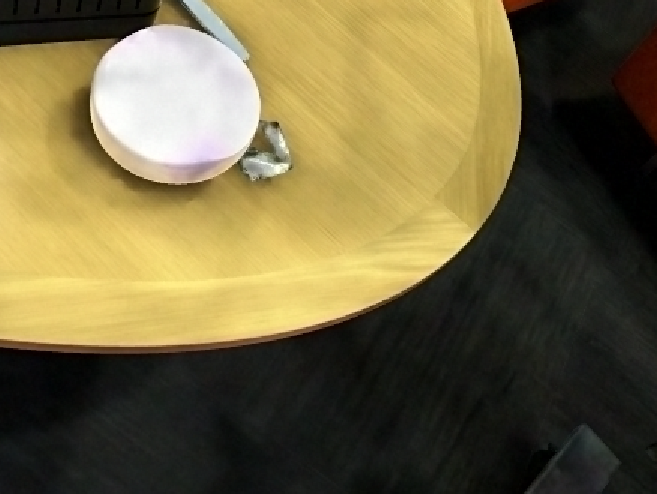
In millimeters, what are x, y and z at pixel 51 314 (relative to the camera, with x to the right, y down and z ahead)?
(-114, 28, 319)

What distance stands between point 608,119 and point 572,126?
108 mm

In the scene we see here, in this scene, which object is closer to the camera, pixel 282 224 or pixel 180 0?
pixel 282 224

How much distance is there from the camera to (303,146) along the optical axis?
0.418 meters

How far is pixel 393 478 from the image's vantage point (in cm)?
94.9

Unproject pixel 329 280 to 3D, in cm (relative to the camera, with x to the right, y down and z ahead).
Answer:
(0.0, 1.6, 37.9)

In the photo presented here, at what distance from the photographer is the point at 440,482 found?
0.969 m

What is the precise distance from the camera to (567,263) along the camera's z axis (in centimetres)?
125.6

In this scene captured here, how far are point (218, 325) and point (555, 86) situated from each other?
4.282 ft

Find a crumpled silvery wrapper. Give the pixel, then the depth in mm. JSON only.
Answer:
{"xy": [251, 162], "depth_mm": 392}

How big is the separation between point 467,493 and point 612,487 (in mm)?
230

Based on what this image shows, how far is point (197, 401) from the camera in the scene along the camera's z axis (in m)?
0.905

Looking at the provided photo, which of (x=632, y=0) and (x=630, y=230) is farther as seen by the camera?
(x=632, y=0)

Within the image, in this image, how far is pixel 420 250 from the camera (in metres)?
0.411

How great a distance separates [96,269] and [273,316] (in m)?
0.081

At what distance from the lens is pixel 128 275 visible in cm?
34.1

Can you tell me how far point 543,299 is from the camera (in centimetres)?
119.5

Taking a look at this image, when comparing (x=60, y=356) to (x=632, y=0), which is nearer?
(x=60, y=356)
